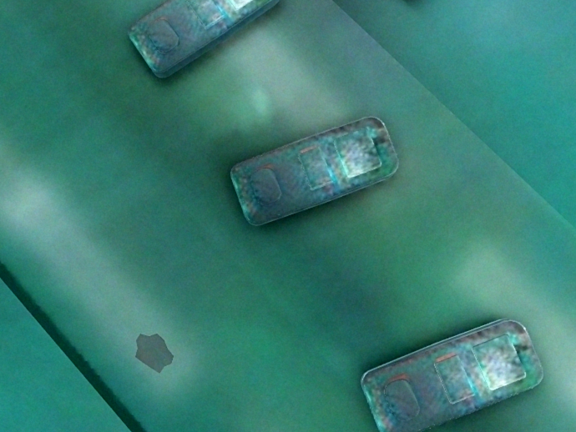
Input: Does the camera see the surface at column 37, row 27 from a shorter distance than the surface at column 528, row 399? (Y/N)
Output: N
Input: distance the surface at column 108, row 299 and the surface at column 12, row 22
Measure in cm. Roughly is fine. Say it as you would aloud.
Output: twenty-three centimetres
Input: Between the surface at column 108, row 13 and the phone at column 163, row 29, what's the distance, in cm? Roughly is fine. Say it as you would aloud.
Output: six centimetres
Input: Distance of the phone at column 163, row 29 from the lens, in cm? Roughly is fine. Say it as you would aloud.
Output: thirty-three centimetres
Input: does the surface at column 191, row 95 sit further than 70 centimetres away from the lens
(Y/N)
Output: N
